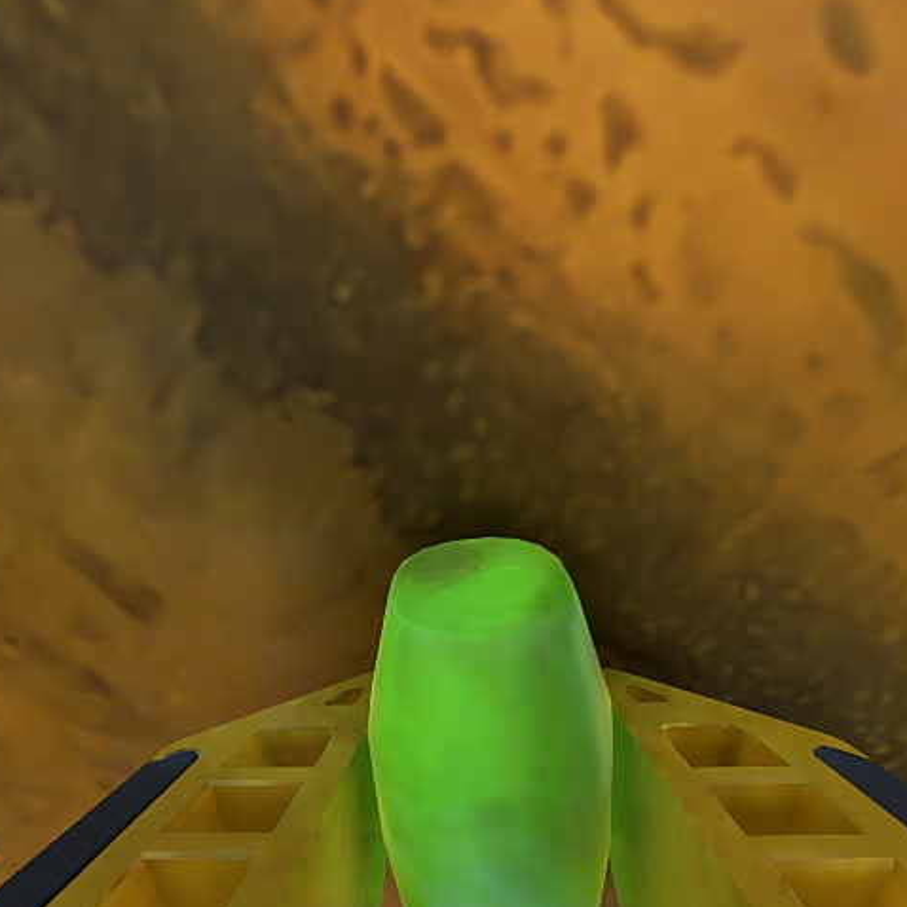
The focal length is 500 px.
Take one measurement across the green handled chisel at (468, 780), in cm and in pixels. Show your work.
Physical span ~ 3.0 cm
Edges: (374, 780), (610, 780)
Span in pixels = 610 - 374 = 236 px
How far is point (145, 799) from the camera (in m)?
0.054
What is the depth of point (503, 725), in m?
0.055
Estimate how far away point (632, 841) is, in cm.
6.7
